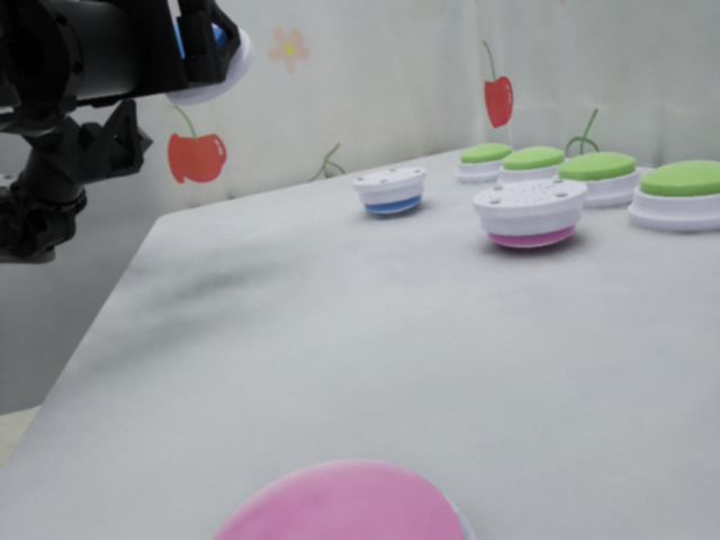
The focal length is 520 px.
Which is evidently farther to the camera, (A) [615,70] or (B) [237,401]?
(A) [615,70]

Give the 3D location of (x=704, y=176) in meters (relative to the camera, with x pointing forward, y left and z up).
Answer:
(0.387, -0.254, 0.069)

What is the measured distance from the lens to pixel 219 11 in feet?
1.281

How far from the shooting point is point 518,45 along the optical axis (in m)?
0.799

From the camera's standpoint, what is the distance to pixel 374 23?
0.909 m

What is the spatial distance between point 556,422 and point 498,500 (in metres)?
0.050

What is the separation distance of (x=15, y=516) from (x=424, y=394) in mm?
185

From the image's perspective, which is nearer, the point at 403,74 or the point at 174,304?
the point at 174,304

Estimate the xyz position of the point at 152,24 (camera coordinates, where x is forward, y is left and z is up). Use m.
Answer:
(0.337, 0.134, 0.158)

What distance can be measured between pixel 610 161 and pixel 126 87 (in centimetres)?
41.3

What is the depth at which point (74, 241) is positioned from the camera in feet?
2.972

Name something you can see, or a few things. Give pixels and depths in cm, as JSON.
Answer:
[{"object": "round button", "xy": [557, 208], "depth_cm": 37.9}, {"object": "green button", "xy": [482, 158], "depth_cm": 68.4}]

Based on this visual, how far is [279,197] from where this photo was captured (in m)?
0.873

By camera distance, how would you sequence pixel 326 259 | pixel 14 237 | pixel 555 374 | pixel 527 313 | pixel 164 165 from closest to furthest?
pixel 555 374
pixel 527 313
pixel 326 259
pixel 14 237
pixel 164 165

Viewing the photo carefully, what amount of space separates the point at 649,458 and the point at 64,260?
955 mm

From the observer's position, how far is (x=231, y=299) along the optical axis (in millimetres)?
432

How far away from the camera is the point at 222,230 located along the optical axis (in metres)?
0.705

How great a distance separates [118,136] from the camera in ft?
2.019
